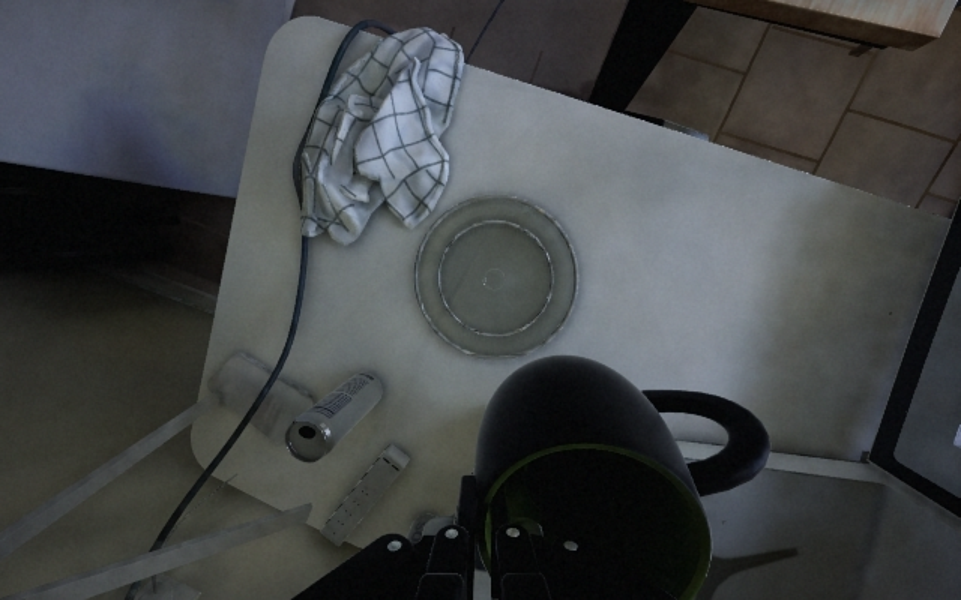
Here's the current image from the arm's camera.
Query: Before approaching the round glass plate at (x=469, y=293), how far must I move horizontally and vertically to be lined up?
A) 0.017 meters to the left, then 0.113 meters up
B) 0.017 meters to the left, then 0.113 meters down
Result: A
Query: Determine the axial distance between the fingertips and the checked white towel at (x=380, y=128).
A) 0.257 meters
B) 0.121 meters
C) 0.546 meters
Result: A
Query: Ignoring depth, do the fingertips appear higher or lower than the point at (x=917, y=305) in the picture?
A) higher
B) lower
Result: B
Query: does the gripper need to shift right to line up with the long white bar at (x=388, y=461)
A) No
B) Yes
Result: A
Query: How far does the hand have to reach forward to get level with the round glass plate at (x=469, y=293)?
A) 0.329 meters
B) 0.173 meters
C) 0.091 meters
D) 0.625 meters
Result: A
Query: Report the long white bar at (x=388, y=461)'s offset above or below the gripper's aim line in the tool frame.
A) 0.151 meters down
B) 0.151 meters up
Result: A
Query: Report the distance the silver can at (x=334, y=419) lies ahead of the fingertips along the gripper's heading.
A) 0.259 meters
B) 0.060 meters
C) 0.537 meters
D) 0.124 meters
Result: A
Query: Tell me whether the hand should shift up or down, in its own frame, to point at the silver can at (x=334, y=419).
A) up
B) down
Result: B
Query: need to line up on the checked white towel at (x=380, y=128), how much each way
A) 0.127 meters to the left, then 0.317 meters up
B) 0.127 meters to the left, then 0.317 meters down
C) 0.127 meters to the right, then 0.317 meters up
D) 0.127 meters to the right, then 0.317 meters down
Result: A
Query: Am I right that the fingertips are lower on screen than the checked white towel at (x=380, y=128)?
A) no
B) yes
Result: B
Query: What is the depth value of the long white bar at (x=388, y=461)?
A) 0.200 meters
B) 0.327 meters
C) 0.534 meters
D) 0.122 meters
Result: C
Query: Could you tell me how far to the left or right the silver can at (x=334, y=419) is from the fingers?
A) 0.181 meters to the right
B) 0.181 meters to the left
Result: B
